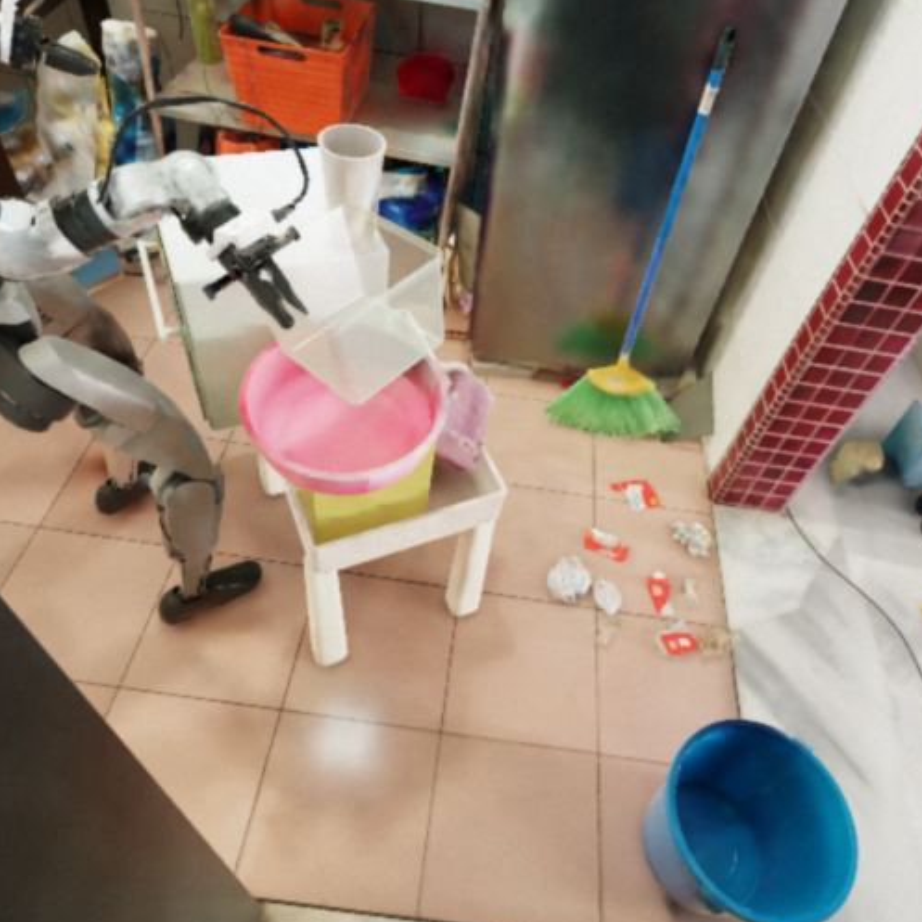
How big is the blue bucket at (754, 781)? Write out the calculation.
True size ≈ 28.1 cm
Edge pixels: (732, 917), (778, 729)
Size in the image = √((778 - 732)² + (917 - 729)²) = 194 px
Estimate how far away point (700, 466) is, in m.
1.817
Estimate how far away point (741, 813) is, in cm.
126.9
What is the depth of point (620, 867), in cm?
119.5
